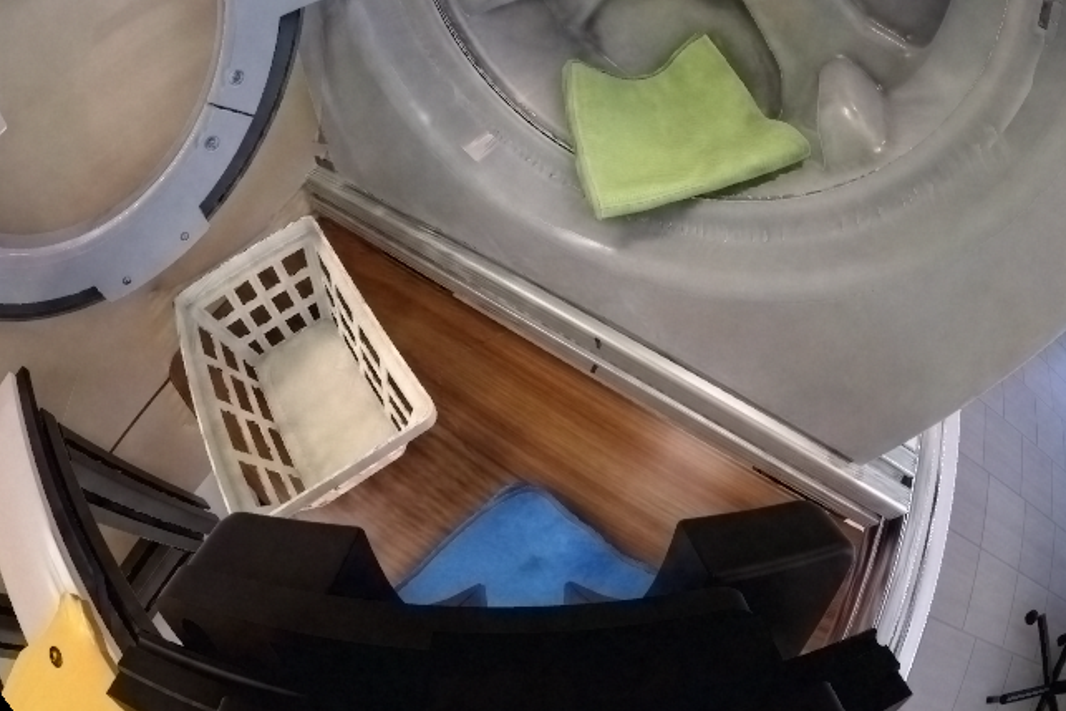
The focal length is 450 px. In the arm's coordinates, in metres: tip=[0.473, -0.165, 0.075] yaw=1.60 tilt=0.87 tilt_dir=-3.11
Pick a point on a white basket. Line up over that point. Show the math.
White basket: pixel (327, 410)
Where the gripper would land: (525, 590)
Gap right in the image ≈ -0.110 m
Gap up in the image ≈ 0.093 m
Image right, in the arm's axes = (cos(yaw), sin(yaw)) = (cos(1.60), sin(1.60)) = (-0.029, 1.000)
Image up, in the arm's axes = (-sin(yaw), cos(yaw)) = (-1.000, -0.029)
Move = gap right · image right + gap up · image up = -0.110 · (-0.029, 1.000) + 0.093 · (-1.000, -0.029) = (-0.090, -0.113) m
Goal = tip + move = (0.473, -0.165) + (-0.090, -0.113) = (0.383, -0.278) m
Distance to move = √((-0.090)² + (-0.113)²) = 0.144 m
Lined up before the move (within 0.02 m)? 0.144 ≥ 0.02, so no
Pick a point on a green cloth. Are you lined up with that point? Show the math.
Green cloth: pixel (697, 98)
Where the gripper would land: (525, 590)
Gap right in the image ≈ 0.093 m
Gap up in the image ≈ 0.211 m
Image right, in the arm's axes = (cos(yaw), sin(yaw)) = (cos(1.60), sin(1.60)) = (-0.029, 1.000)
Image up, in the arm's axes = (-sin(yaw), cos(yaw)) = (-1.000, -0.029)
Move = gap right · image right + gap up · image up = 0.093 · (-0.029, 1.000) + 0.211 · (-1.000, -0.029) = (-0.214, 0.087) m
Goal = tip + move = (0.473, -0.165) + (-0.214, 0.087) = (0.259, -0.078) m
Distance to move = √((-0.214)² + 0.087²) = 0.231 m
Lined up (within 0.02 m)? 0.231 ≥ 0.02, so no
